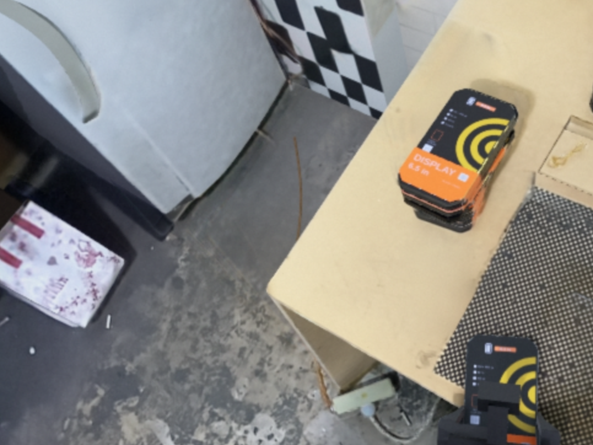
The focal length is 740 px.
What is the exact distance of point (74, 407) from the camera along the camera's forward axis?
1868 mm

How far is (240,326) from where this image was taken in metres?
1.848

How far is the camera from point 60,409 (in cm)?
187.5

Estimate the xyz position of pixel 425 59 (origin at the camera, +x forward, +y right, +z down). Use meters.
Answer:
(1.148, 0.201, -0.254)

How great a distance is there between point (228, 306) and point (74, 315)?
397 mm

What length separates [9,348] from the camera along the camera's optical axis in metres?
1.989

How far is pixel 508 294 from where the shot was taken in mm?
959

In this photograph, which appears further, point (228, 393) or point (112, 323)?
point (112, 323)

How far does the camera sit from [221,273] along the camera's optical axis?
1.924m

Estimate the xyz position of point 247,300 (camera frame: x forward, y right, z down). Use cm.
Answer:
(187.3, -12.5, 19.8)

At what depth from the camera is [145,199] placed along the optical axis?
195.0 cm

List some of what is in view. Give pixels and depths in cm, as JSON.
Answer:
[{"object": "beige board", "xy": [588, 176], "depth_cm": 100.1}]

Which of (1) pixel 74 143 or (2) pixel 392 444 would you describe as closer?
(2) pixel 392 444

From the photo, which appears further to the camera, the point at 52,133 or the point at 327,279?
the point at 52,133

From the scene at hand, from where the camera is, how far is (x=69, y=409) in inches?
73.57

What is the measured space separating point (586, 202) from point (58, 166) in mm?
1657

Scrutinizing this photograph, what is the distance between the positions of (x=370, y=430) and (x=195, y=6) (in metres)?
1.013

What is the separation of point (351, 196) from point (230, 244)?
0.918 meters
